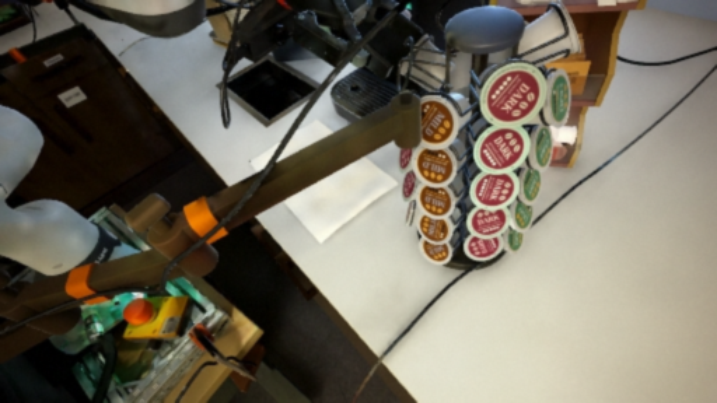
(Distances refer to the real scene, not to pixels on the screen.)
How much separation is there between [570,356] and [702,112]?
53.8 cm

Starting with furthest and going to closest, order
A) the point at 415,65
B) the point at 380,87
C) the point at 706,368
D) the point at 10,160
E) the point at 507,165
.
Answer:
1. the point at 380,87
2. the point at 10,160
3. the point at 706,368
4. the point at 415,65
5. the point at 507,165

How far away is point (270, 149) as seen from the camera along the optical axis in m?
0.78

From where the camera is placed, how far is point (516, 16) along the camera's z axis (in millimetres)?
302

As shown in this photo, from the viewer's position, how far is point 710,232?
502 millimetres

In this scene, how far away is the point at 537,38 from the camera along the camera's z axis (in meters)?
0.31

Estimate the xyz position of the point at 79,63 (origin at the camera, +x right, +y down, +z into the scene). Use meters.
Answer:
(-1.317, -0.650, 1.654)

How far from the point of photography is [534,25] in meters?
0.32

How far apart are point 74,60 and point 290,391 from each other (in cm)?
173.0

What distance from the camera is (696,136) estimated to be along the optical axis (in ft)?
1.99

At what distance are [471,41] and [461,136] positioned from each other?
0.20 m

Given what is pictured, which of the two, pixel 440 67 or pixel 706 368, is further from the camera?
pixel 706 368

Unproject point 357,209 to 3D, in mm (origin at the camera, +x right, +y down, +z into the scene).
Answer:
(-1, 14, 629)

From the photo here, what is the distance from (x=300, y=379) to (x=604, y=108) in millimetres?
1250

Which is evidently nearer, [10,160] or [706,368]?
[706,368]

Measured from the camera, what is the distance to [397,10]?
222 mm

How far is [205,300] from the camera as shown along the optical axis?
69.5 centimetres
